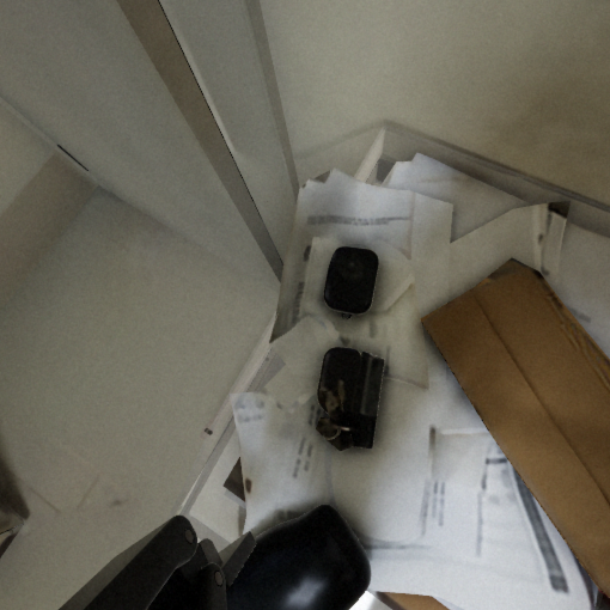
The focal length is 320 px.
[INFO] the black key fob at (357,267) z-depth: 25.3cm.
[INFO] the brown envelope at (583,420) vs the point at (90,190) closest: The brown envelope at (583,420).
[INFO] sensor-to-point at (477,321) distance: 23.0cm.
[INFO] the point at (439,449) camera distance: 22.2cm.
[INFO] larger camera distance the point at (237,278) or the point at (520,38): The point at (237,278).
[INFO] the point at (41,328) depth value: 118.6cm.
[INFO] measured distance the point at (90,190) to the black key fob at (357,267): 143.3cm.
